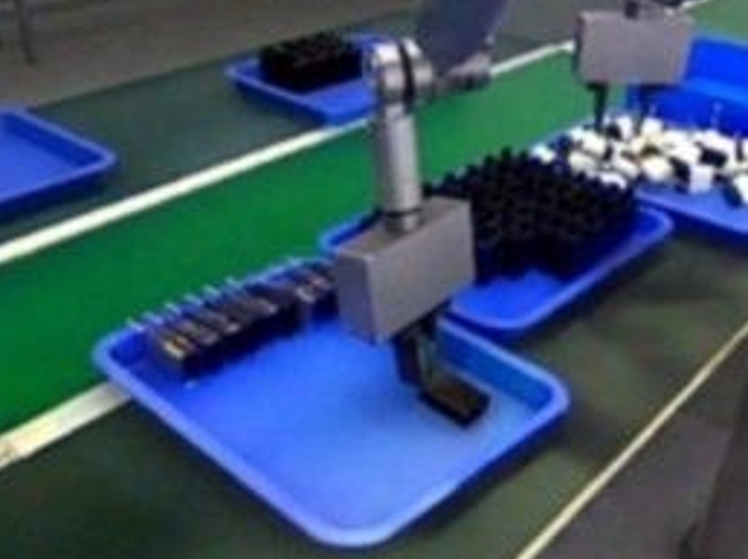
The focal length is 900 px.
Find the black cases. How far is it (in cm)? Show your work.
Location: (294, 62)
Endpoints: (261, 75), (362, 51)
Span in the image = √((362 - 261)² + (75 - 51)²) = 104 px
Real span ≈ 19.6 cm
Distance from the camera = focal length × real span / span in the image = 900 × 19.6 / 104 = 169.6 cm
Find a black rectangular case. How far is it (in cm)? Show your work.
Location: (445, 386)
Endpoints: (426, 381), (480, 414)
Span in the image = √((480 - 426)² + (414 - 381)²) = 63 px
Real span ≈ 6.4 cm
Distance from the camera = focal length × real span / span in the image = 900 × 6.4 / 63 = 91.4 cm
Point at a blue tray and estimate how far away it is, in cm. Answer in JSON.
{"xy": [285, 433], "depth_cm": 84.8}
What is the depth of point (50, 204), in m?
1.223
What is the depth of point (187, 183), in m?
1.296
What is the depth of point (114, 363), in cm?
86.8
